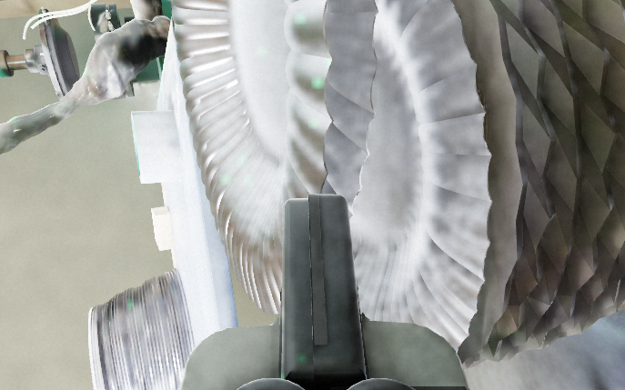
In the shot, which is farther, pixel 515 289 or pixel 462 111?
pixel 515 289

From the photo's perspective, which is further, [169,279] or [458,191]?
[169,279]

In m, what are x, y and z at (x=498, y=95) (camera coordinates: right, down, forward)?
(0.056, -0.030, 0.141)

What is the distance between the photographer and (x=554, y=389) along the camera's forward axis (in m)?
1.122

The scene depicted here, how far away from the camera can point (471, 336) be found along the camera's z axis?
16.2 cm

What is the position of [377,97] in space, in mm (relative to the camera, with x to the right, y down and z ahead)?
(27, -40, 192)

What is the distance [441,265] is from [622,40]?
78 millimetres

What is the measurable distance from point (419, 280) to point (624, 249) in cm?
6.2

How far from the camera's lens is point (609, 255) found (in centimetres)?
14.3

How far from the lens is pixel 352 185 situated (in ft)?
0.410

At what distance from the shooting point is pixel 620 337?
36.31 inches

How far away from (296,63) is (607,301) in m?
0.134

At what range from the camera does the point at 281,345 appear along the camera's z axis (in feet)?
0.202

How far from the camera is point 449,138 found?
12.2cm

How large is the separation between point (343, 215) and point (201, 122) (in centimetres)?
19.1

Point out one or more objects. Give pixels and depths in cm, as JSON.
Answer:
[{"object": "short open cylinder", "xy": [162, 141], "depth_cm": 47.1}, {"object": "lumpy grey rod", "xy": [105, 58], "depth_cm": 74.7}]

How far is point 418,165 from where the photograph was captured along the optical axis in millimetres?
177

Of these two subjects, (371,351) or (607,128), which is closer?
(371,351)
